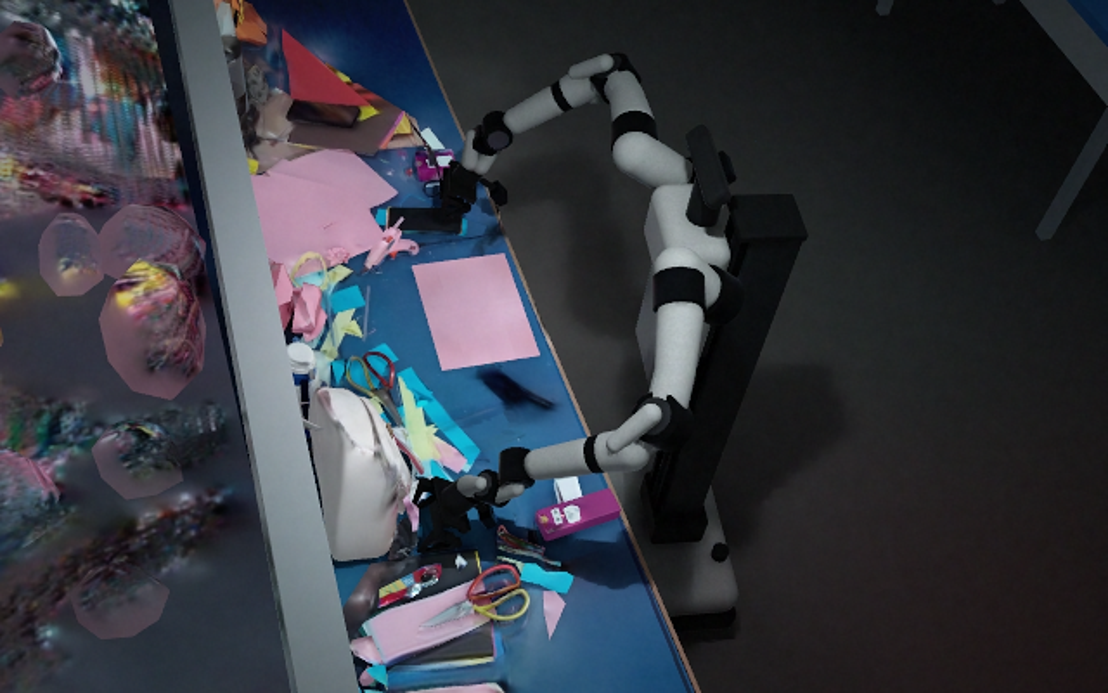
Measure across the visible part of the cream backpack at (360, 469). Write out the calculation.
Actual span: about 31.0 cm
Opposite edges: (344, 388), (379, 556)
Apparent span = sqrt((379 - 344)^2 + (556 - 388)^2) = 172 px
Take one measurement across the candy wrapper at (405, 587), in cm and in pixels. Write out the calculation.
Actual span: about 12.9 cm
Opposite edges: (377, 603), (441, 569)
Apparent span = sqrt((441 - 377)^2 + (603 - 569)^2) = 72 px
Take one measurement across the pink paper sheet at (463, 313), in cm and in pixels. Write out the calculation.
Actual span: about 20.8 cm
Opposite edges: (429, 324), (519, 297)
Apparent span = sqrt((519 - 429)^2 + (324 - 297)^2) = 94 px
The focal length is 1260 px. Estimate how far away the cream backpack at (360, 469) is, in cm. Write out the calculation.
Distance = focal length * actual span / apparent span = 1260 * 31.0 / 172 = 227.1 cm
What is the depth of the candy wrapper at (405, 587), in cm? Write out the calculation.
Distance = focal length * actual span / apparent span = 1260 * 12.9 / 72 = 225.8 cm
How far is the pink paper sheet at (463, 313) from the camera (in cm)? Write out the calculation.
Distance = focal length * actual span / apparent span = 1260 * 20.8 / 94 = 278.8 cm
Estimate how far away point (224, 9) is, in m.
3.019
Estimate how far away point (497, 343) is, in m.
2.643
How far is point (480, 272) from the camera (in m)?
2.765
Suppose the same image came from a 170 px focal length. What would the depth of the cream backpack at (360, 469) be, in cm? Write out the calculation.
Distance = focal length * actual span / apparent span = 170 * 31.0 / 172 = 30.6 cm
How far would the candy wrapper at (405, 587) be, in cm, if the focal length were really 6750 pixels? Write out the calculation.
Distance = focal length * actual span / apparent span = 6750 * 12.9 / 72 = 1209.4 cm
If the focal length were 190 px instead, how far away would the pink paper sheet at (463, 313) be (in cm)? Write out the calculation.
Distance = focal length * actual span / apparent span = 190 * 20.8 / 94 = 42.0 cm
